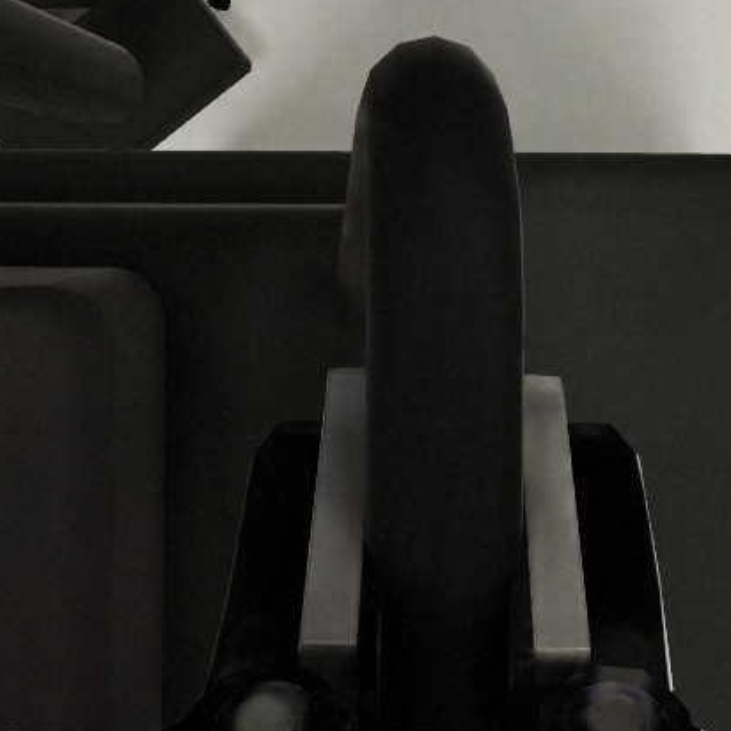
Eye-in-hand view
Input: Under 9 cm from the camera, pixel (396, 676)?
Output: no
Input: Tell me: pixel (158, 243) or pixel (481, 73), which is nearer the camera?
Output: pixel (481, 73)
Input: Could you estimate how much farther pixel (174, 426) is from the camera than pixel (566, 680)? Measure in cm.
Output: 11.2 cm
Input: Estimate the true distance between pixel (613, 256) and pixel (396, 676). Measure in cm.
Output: 14.2 cm
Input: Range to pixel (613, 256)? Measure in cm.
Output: 24.9 cm
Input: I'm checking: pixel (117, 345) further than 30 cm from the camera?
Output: no
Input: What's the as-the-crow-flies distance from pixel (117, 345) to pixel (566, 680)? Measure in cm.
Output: 10.4 cm
